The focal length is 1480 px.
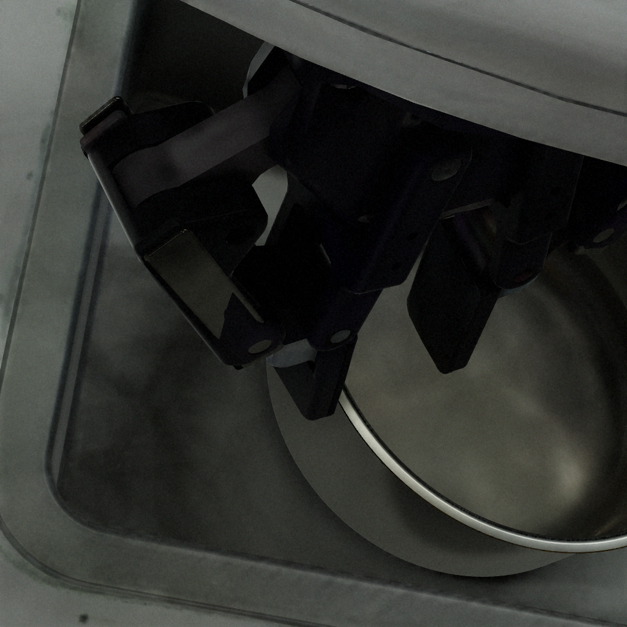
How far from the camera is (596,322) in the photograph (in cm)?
45.9

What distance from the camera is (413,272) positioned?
0.448 m

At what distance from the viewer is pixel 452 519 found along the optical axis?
1.163 feet

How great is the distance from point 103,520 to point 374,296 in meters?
0.131

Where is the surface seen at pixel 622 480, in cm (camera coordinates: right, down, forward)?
(9.1, 4.9, 43.6)

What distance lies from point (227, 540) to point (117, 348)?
6.1 cm

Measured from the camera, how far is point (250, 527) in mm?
403

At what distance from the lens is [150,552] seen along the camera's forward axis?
0.323m

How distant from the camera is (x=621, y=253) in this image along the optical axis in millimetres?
442

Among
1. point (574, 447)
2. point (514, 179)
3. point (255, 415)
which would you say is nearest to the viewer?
point (514, 179)

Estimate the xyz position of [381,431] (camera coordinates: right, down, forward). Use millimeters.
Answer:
(19, 34, 425)

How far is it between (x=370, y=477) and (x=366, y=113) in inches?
5.83

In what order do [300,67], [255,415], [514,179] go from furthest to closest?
[255,415] → [514,179] → [300,67]

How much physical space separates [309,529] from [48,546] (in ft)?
0.353

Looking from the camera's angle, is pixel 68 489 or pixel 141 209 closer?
pixel 141 209

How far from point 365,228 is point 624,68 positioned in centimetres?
14.2

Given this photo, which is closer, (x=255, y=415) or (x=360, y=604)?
(x=360, y=604)

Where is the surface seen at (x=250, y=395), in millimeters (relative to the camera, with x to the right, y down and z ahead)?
(-18, 23, 418)

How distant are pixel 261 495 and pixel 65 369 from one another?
0.093m

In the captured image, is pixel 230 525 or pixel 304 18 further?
pixel 230 525

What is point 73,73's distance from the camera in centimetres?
36.0

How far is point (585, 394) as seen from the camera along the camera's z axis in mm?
451

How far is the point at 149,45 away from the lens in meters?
0.421
